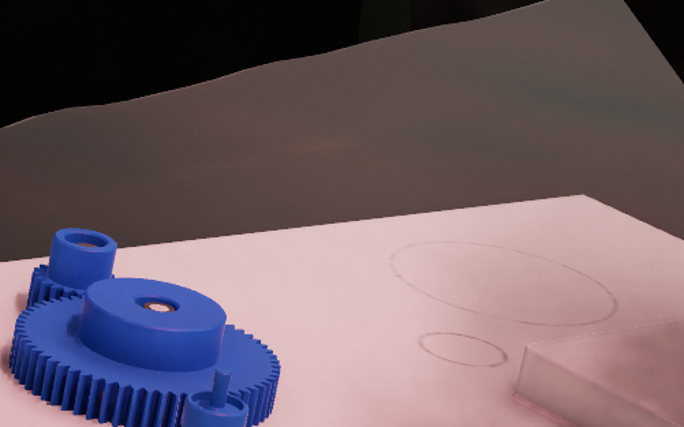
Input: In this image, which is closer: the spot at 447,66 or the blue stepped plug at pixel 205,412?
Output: the blue stepped plug at pixel 205,412
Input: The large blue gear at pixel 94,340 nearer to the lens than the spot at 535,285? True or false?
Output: true
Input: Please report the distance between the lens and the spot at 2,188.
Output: roughly 943 millimetres
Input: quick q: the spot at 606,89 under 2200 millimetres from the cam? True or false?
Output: true
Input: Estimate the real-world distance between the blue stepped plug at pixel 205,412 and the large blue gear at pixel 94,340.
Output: roughly 75 millimetres
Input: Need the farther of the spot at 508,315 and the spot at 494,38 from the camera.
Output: the spot at 494,38
